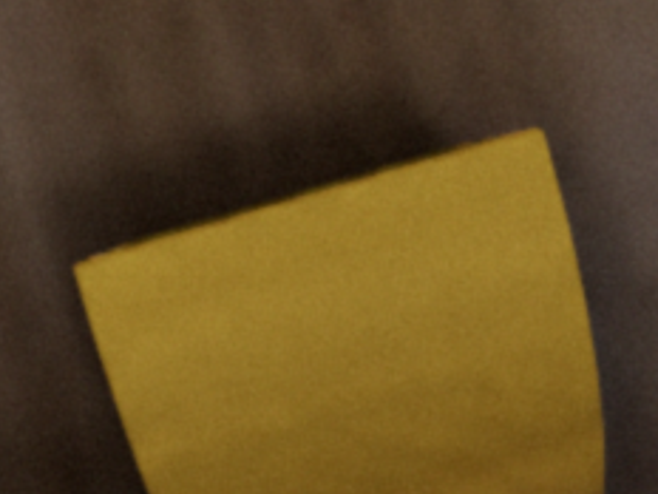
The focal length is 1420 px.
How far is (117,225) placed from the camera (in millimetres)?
123

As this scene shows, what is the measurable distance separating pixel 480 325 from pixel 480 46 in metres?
0.04

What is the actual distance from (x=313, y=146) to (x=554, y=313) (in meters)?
0.04

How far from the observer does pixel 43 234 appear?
123 mm

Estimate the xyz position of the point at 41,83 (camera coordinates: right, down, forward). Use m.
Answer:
(-0.025, -0.014, 0.122)

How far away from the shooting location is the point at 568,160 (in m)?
0.12

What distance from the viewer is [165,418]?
0.306 ft

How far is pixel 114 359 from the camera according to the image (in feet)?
0.30

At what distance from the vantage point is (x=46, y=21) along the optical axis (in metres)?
0.12

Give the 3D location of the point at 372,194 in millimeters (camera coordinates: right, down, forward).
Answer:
(3, -3, 92)

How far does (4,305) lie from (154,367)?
3.5 cm

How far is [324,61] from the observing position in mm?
124

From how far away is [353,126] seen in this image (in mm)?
124

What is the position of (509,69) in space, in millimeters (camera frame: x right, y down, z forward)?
(15, -15, 125)

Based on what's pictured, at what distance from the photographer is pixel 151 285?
9.1cm
